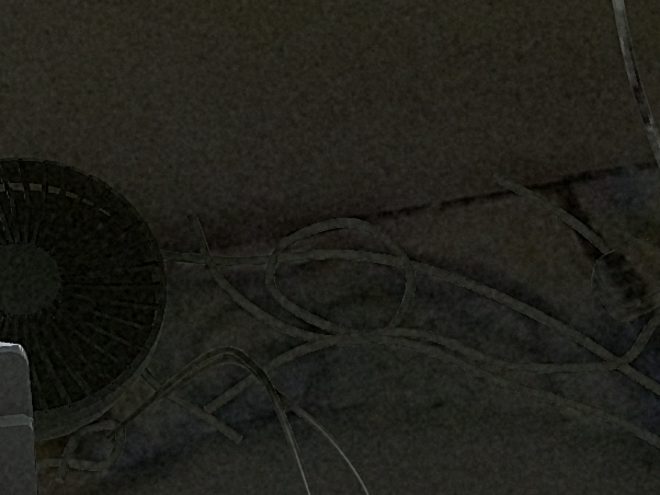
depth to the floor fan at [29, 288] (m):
2.09
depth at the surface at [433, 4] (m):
2.37
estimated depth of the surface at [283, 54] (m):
2.33
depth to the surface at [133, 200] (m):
2.24
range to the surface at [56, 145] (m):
2.27
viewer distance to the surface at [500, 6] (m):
2.37
